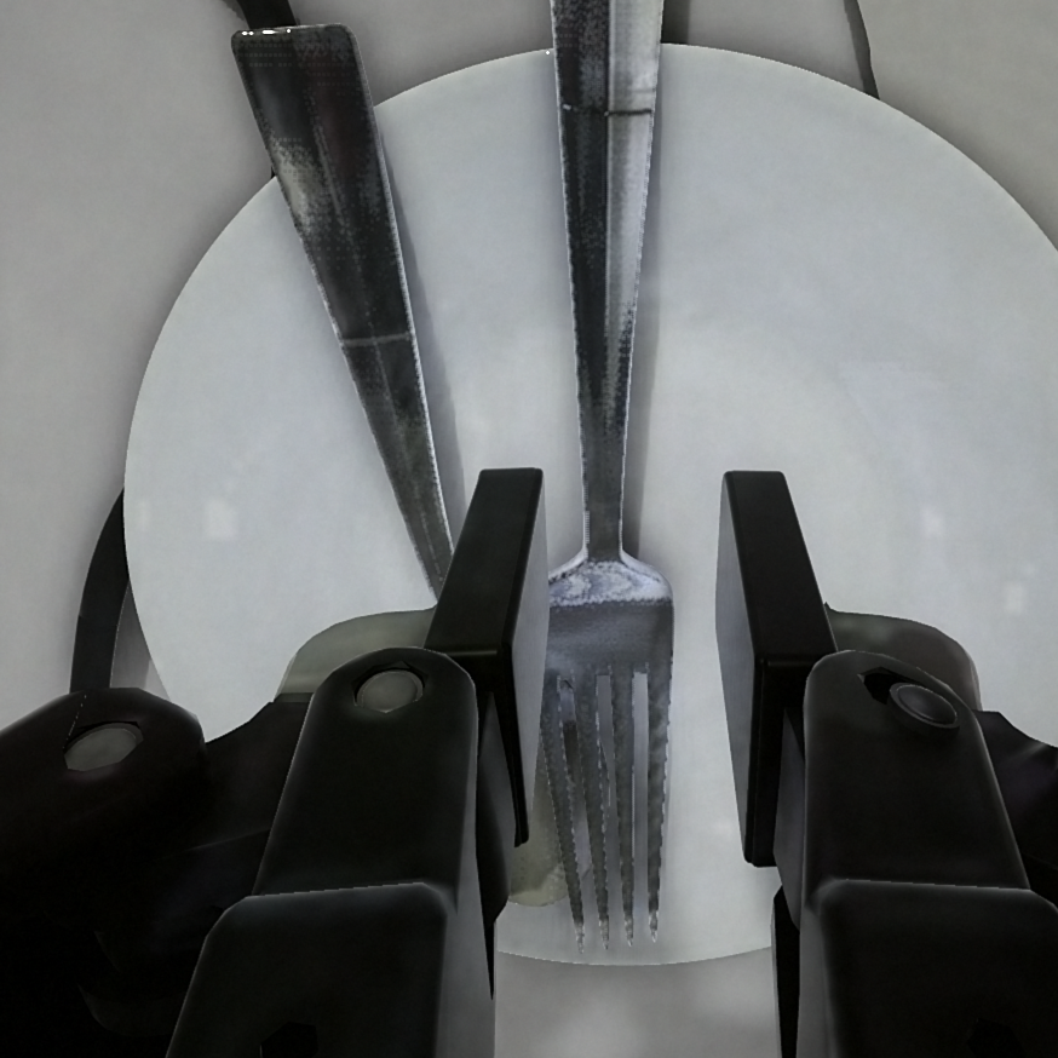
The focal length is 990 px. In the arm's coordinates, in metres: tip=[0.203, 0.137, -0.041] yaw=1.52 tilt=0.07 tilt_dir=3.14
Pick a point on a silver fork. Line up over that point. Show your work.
Silver fork: pixel (608, 104)
Going straight down, the gripper lands at: (626, 434)
Error right in the picture ≈ -0.002 m
Error up in the picture ≈ 0.049 m
Picture right, in the arm's axes = (cos(yaw), sin(yaw)) = (cos(1.52), sin(1.52)) = (0.051, 0.999)
Picture up, in the arm's axes = (-sin(yaw), cos(yaw)) = (-0.999, 0.051)
Move = error right · picture right + error up · picture up = -0.002 · (0.051, 0.999) + 0.049 · (-0.999, 0.051) = (-0.049, 0.001) m
Target = tip + move = (0.203, 0.137) + (-0.049, 0.001) = (0.154, 0.138) m
Length of the move = √((-0.049)² + 0.001²) = 0.049 m
Lined up before the move (within 0.02 m)? 0.049 ≥ 0.02, so no
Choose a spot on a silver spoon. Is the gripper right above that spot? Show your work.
Silver spoon: pixel (351, 259)
Going straight down, the gripper lands at: (626, 434)
Error right in the picture ≈ -0.040 m
Error up in the picture ≈ 0.028 m
Picture right, in the arm's axes = (cos(yaw), sin(yaw)) = (cos(1.52), sin(1.52)) = (0.051, 0.999)
Picture up, in the arm's axes = (-sin(yaw), cos(yaw)) = (-0.999, 0.051)
Move = error right · picture right + error up · picture up = -0.040 · (0.051, 0.999) + 0.028 · (-0.999, 0.051) = (-0.030, -0.039) m
Target = tip + move = (0.203, 0.137) + (-0.030, -0.039) = (0.173, 0.098) m
Length of the move = √((-0.030)² + (-0.039)²) = 0.049 m
Lined up (within 0.02 m)? 0.049 ≥ 0.02, so no
